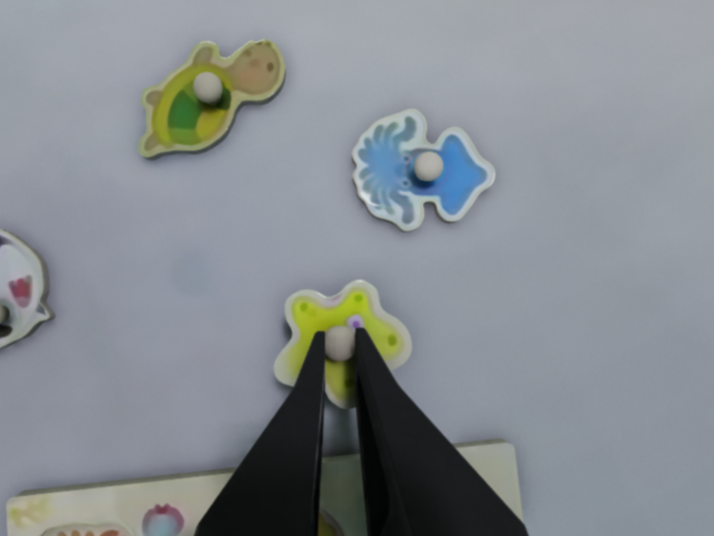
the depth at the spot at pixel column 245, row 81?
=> The camera is 17.2 centimeters from the spot at pixel column 245, row 81.
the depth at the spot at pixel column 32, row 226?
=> The camera is 15.8 centimeters from the spot at pixel column 32, row 226.
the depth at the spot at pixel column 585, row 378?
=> The camera is 17.7 centimeters from the spot at pixel column 585, row 378.
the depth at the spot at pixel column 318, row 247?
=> The camera is 17.1 centimeters from the spot at pixel column 318, row 247.
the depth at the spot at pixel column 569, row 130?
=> The camera is 19.0 centimeters from the spot at pixel column 569, row 130.
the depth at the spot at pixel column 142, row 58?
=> The camera is 17.3 centimeters from the spot at pixel column 142, row 58.
